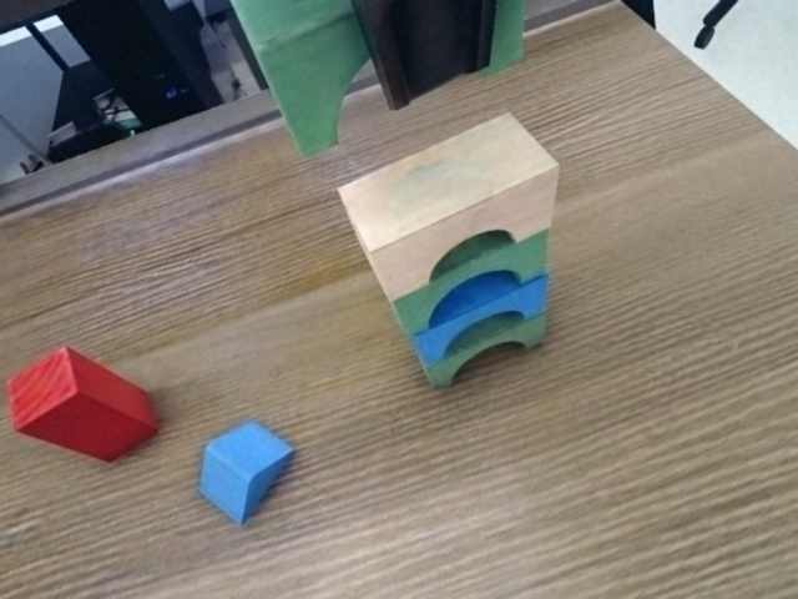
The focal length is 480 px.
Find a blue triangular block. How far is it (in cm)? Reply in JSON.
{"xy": [237, 486], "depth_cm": 21.5}
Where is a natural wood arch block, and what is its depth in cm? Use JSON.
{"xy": [440, 205], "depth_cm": 14.0}
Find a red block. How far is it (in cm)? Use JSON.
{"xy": [51, 391], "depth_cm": 20.6}
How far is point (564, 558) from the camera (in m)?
0.191
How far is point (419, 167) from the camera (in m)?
0.150
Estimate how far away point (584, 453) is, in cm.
20.9
